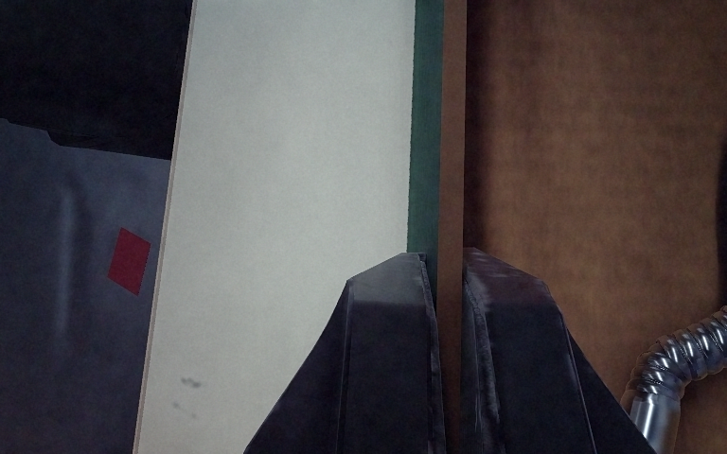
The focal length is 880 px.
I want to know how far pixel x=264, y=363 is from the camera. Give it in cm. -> about 18.8 cm
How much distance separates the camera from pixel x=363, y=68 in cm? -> about 20.6 cm
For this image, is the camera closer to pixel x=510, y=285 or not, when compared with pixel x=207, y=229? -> yes
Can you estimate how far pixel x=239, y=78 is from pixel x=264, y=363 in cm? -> about 6.7 cm
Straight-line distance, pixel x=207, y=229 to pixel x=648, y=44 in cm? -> about 11.0 cm
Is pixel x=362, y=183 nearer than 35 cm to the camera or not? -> yes
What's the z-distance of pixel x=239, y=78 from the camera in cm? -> about 20.6 cm
